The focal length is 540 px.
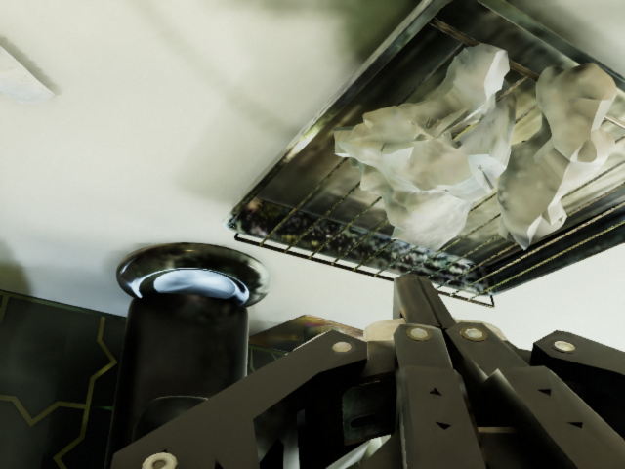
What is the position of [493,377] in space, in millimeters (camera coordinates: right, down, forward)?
(34, 27, 101)

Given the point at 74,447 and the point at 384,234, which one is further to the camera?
the point at 74,447

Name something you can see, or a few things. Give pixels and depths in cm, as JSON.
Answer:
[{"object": "wire grid", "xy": [302, 256], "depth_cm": 44.3}, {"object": "crumpled paper towel", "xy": [434, 188], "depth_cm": 28.2}, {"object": "crumpled white cloth", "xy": [574, 124], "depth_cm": 26.6}, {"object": "white sheet", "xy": [27, 86], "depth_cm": 29.3}]

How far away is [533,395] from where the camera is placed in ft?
0.308

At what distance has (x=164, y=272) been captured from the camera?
1.678 ft

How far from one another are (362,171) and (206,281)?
0.273 m

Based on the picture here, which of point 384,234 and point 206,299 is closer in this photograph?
point 384,234

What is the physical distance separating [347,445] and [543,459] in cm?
4.6

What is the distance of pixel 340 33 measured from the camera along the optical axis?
0.929 feet

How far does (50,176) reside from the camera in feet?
1.297

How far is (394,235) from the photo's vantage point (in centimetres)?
35.1

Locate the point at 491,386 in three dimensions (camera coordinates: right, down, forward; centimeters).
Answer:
(3.4, 2.9, 10.2)

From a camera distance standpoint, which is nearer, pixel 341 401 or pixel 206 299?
pixel 341 401

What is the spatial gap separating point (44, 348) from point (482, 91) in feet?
1.762

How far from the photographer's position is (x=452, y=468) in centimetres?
7.6

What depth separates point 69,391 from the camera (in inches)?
23.32

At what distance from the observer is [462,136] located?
0.925 feet

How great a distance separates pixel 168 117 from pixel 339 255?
18.7 cm
